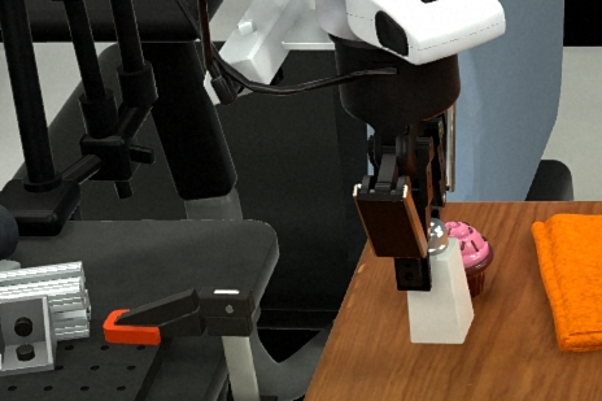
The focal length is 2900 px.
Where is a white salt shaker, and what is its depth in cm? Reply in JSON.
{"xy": [443, 319], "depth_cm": 185.8}
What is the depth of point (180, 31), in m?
2.43
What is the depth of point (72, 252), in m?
2.12
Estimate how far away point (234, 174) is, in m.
2.55
